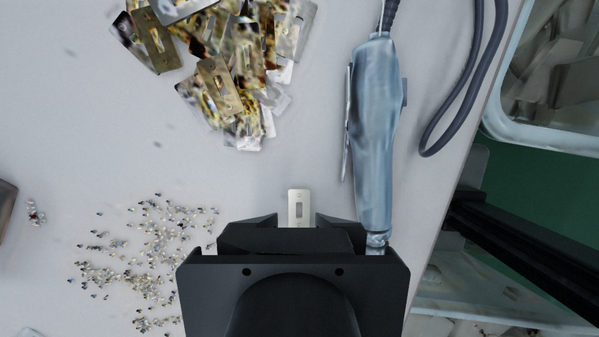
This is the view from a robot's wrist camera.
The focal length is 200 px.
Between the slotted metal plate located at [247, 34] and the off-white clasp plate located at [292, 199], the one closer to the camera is the slotted metal plate.
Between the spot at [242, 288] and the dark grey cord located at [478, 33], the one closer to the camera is the spot at [242, 288].
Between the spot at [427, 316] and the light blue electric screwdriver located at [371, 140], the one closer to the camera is the light blue electric screwdriver located at [371, 140].
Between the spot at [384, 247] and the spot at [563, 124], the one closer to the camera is the spot at [384, 247].
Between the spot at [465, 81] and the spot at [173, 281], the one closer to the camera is the spot at [465, 81].
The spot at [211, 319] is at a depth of 3.6 inches.
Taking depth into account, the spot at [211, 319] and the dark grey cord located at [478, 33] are 11.0 inches apart.
